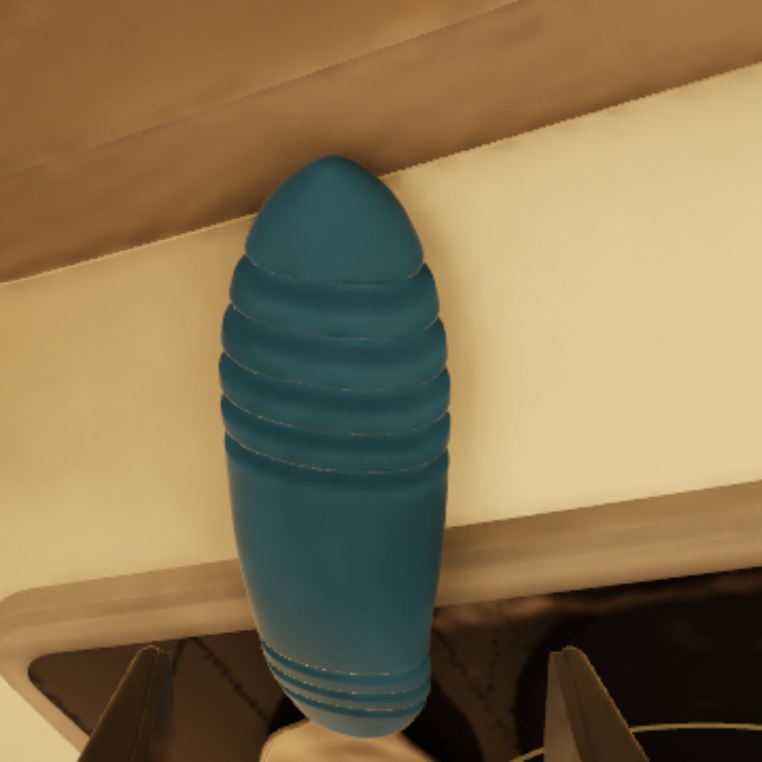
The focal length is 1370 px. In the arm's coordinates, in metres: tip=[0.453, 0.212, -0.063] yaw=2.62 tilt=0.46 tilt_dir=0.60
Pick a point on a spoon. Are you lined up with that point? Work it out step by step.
Spoon: pixel (321, 308)
Spot straight below the gripper: (387, 581)
Gap right in the image ≈ -0.007 m
Gap up in the image ≈ 0.033 m
Image right, in the arm's axes = (cos(yaw), sin(yaw)) = (cos(2.62), sin(2.62)) = (-0.867, 0.498)
Image up, in the arm's axes = (-sin(yaw), cos(yaw)) = (-0.498, -0.867)
Move = gap right × image right + gap up × image up = -0.007 × (-0.867, 0.498) + 0.033 × (-0.498, -0.867) = (-0.010, -0.032) m
Goal = tip + move = (0.453, 0.212) + (-0.010, -0.032) = (0.443, 0.180) m
Length of the move = √((-0.010)² + (-0.032)²) = 0.034 m
Lined up (within 0.02 m)? 0.034 ≥ 0.02, so no
